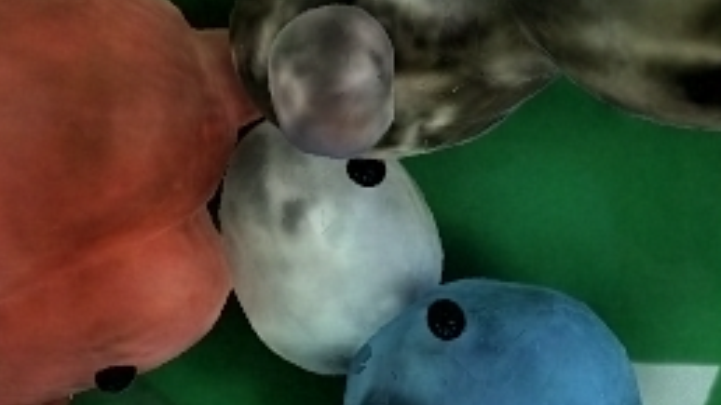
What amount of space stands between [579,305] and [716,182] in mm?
27

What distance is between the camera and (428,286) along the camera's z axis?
7.1 centimetres

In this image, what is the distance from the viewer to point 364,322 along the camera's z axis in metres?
0.070

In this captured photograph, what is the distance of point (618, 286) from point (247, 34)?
0.054m

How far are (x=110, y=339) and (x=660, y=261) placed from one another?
0.203 ft

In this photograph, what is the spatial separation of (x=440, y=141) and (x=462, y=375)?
21 millimetres

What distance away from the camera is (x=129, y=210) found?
0.218 feet

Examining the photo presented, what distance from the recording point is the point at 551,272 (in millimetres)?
86

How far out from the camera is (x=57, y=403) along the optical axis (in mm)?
94

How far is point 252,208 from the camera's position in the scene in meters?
0.069

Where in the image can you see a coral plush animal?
(79, 163)

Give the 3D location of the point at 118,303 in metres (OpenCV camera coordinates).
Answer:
(-0.023, 0.010, 0.071)

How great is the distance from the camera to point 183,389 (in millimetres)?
109

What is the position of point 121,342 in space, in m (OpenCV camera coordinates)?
(-0.023, 0.014, 0.072)

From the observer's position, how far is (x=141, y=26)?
0.067 meters
